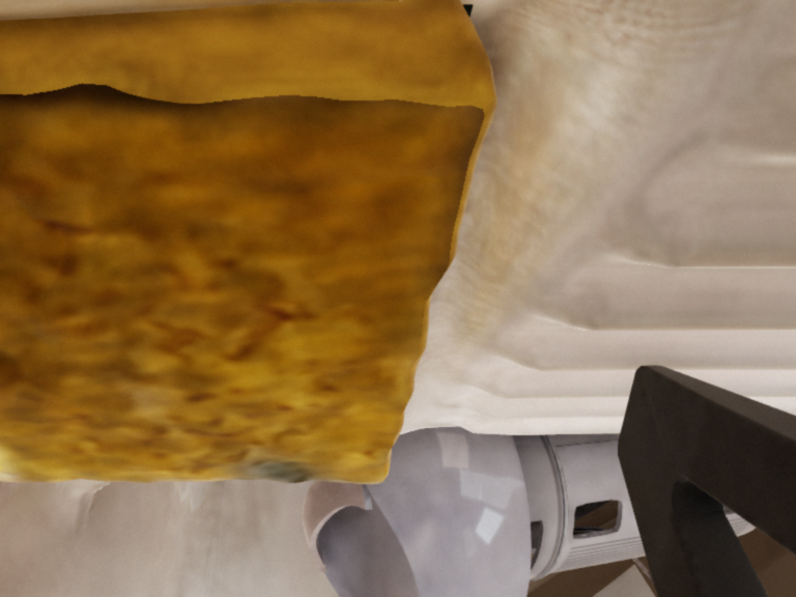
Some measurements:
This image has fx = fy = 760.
the surface at (x=419, y=357) lateral offset relative to the gripper = Right by 19 mm
the surface at (x=424, y=542) lateral offset relative to the gripper = Right by 36 mm
the surface at (x=419, y=357) distance from lens = 107 mm
forward reach from fingertips to the surface at (x=424, y=542) = 79 mm
